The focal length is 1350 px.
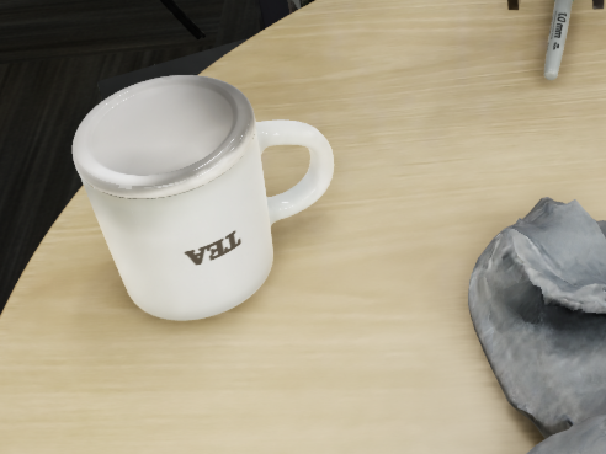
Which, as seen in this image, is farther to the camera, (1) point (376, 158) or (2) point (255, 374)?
(1) point (376, 158)

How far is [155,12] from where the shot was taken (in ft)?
7.978

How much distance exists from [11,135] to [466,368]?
1643mm

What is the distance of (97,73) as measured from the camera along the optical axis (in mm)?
2318

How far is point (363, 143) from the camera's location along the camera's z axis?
84.7 cm

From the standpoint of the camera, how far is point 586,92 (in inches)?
33.51

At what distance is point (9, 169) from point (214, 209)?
151.9cm

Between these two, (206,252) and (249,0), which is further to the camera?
(249,0)

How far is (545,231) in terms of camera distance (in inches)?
27.95

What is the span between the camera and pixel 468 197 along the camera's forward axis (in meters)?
0.794

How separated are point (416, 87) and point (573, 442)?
35.3 cm

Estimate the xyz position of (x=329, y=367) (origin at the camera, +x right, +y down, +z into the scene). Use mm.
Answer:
(14, 74, 711)

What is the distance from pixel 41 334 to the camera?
763 millimetres

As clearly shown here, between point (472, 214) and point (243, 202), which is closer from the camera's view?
point (243, 202)

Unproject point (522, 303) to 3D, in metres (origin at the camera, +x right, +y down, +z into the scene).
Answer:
(0.111, 0.039, 0.687)

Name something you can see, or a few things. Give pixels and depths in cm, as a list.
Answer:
- white mug (143, 138): 71.3 cm
- marker pen (549, 67): 86.0 cm

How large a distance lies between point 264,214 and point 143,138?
80 mm

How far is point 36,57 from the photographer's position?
2388 mm
